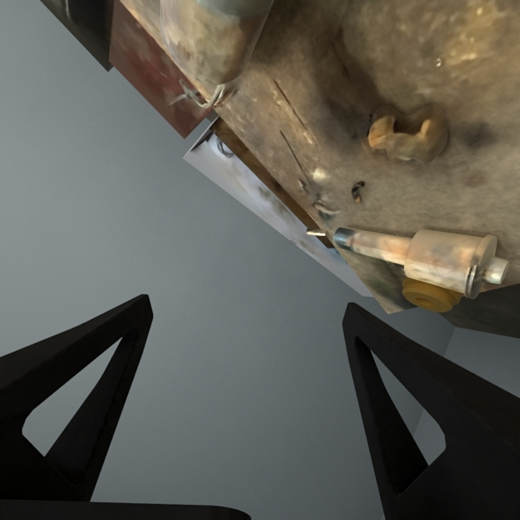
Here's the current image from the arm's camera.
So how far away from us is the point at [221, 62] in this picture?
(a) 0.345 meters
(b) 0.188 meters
(a) 0.345 meters

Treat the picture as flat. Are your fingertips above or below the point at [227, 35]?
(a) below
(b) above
(a) below

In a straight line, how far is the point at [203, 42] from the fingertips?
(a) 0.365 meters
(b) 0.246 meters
(a) 0.365 meters

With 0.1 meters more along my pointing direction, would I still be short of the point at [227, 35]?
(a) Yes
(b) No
(a) Yes

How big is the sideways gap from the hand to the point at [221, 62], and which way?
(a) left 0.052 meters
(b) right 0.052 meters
(a) left 0.052 meters

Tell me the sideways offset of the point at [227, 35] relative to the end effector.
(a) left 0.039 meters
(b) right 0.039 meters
(a) left 0.039 meters

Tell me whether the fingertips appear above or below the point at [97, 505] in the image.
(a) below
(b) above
(b) above

